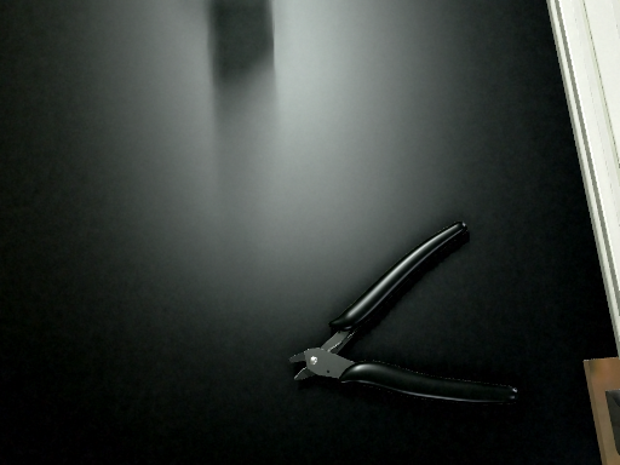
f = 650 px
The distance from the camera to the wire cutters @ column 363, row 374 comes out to 335 millimeters.
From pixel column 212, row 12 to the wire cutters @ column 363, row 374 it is 236 millimeters.
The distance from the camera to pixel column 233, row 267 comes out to 365 millimeters.
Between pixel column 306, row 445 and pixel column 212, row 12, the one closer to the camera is pixel column 306, row 445.
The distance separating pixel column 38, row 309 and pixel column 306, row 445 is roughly 171 millimeters.
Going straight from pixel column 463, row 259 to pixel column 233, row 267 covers 127 millimeters.
